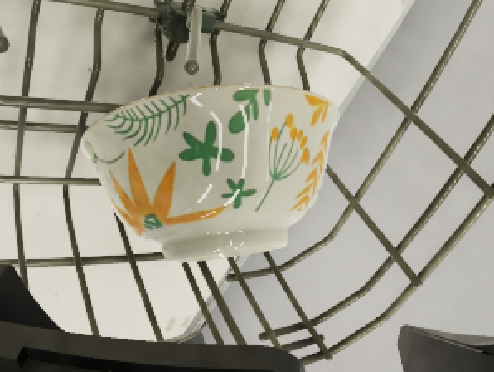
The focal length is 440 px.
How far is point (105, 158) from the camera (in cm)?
16.3
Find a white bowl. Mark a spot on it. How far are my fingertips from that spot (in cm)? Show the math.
Where the fingertips would meet: at (302, 340), depth ≈ 14.8 cm
White bowl: at (252, 146), depth ≈ 15.7 cm
Ahead = object depth − fingertip depth = 15.7 − 14.8 = 0.9 cm
Right of the fingertips ≈ -1.8 cm
Down from the fingertips ≈ -7.1 cm
Distance = √(ahead² + right² + down²) = √(0.9² + (-1.8)² + (-7.1)²) = 7.4 cm
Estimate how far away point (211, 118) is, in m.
0.152
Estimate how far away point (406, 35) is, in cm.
34.3
